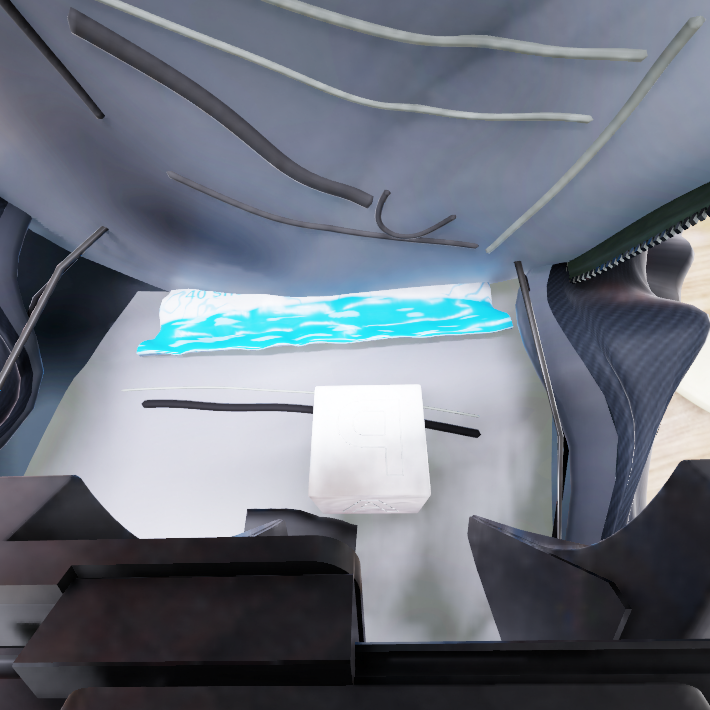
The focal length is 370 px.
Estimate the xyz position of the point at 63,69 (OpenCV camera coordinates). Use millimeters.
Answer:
(-85, -83, 110)

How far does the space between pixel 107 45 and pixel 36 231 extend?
0.556 feet

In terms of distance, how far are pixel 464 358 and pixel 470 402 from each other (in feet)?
0.092

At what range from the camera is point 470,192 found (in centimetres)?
13.6

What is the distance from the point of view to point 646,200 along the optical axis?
0.132 metres

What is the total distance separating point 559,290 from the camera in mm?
190

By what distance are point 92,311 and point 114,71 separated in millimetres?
179

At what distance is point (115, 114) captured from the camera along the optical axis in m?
0.123

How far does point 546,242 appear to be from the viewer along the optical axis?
0.543 feet

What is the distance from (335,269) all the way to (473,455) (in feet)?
0.421

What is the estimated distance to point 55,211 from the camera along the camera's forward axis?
18.5 cm

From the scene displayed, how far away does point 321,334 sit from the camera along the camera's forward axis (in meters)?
0.225

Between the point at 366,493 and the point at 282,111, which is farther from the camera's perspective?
the point at 366,493

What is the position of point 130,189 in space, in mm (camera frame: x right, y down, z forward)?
(-94, -69, 157)

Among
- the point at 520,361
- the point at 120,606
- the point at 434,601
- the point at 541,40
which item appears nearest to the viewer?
the point at 120,606

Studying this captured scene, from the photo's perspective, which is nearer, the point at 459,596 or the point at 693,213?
the point at 693,213

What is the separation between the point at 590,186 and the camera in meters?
0.123
